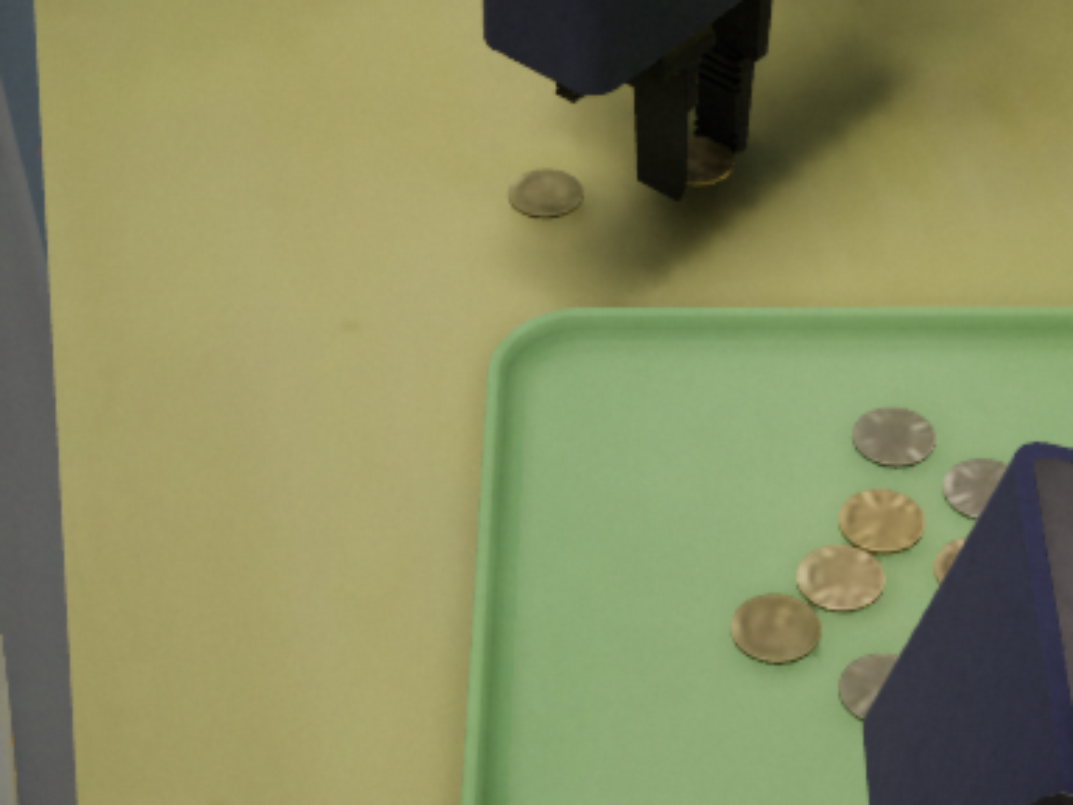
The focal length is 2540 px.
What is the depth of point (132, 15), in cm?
87.4
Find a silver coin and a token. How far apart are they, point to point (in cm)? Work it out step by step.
Silver coin: pixel (909, 431), depth ≈ 72.5 cm
Token: pixel (859, 518), depth ≈ 69.9 cm
Gap in the image plane ≈ 2.8 cm
Depth gap = 72.5 − 69.9 = 2.6 cm
Total distance = √(gap in the image plane² + depth gap²) = √(2.8² + 2.6²) = 3.8 cm
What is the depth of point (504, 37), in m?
0.708
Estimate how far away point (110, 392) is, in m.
0.736
